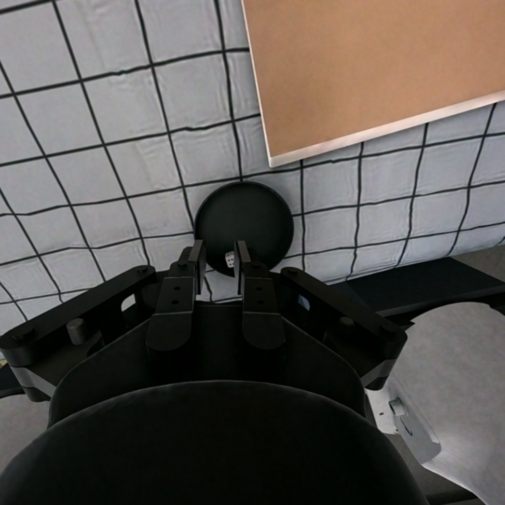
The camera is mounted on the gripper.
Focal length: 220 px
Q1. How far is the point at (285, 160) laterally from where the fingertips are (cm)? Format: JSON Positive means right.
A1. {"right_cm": 5.0}

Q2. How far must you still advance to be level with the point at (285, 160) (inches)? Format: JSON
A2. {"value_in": 1.6}

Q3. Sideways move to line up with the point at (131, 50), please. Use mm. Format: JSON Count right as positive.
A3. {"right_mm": -52}

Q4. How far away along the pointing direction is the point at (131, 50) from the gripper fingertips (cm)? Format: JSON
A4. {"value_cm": 5.1}

